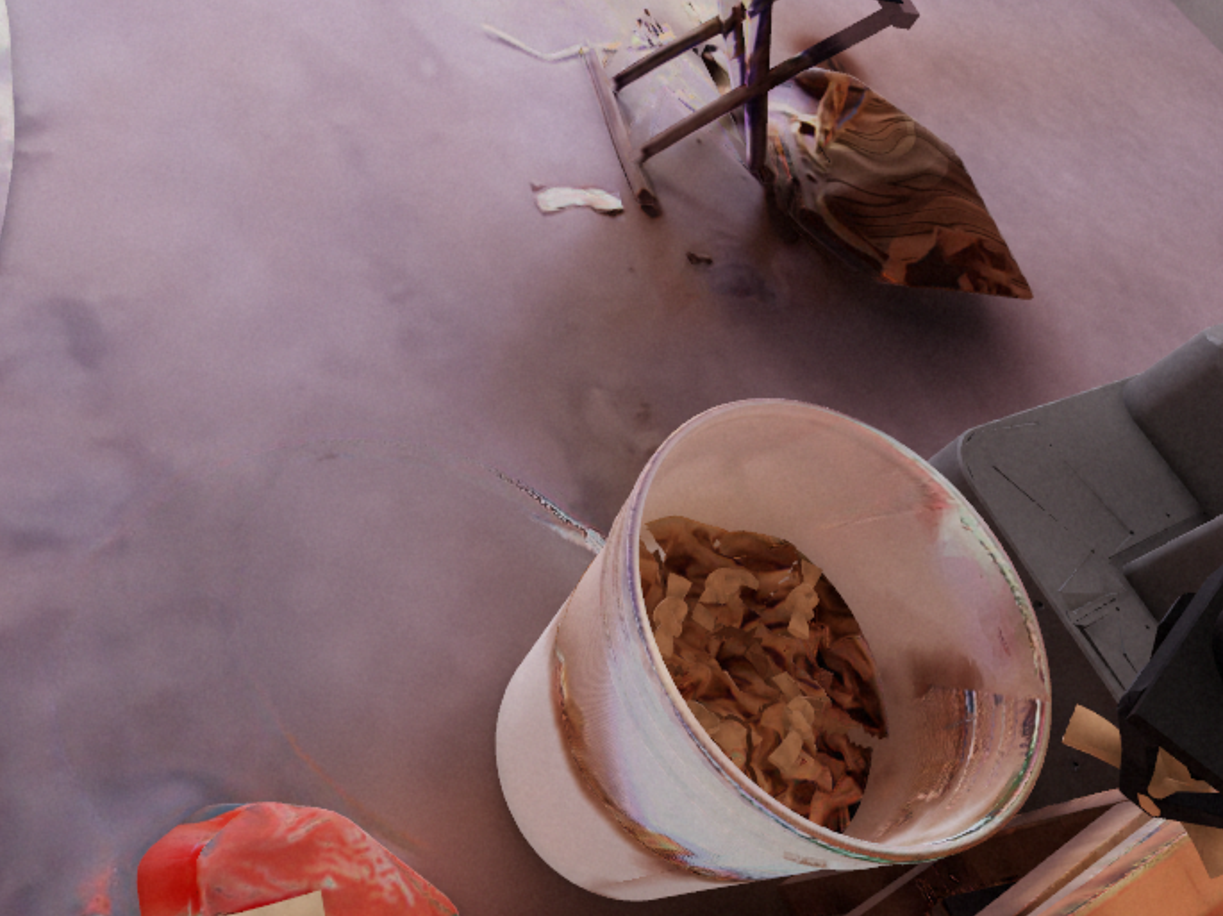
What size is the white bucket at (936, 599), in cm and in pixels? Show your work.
Real size ≈ 39.1 cm
Edges: (512, 675), (1031, 604)
Apparent size = √((1031 − 512)² + (675 − 604)²) = 524 px
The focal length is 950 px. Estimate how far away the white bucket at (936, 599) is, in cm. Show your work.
Depth = focal length × real size ÷ apparent size = 950 × 39.1 ÷ 524 = 70.9 cm
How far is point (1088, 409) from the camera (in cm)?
97.4
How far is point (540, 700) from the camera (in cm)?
70.9
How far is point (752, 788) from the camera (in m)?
0.492
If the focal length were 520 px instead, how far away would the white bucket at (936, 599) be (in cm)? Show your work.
Depth = focal length × real size ÷ apparent size = 520 × 39.1 ÷ 524 = 38.8 cm
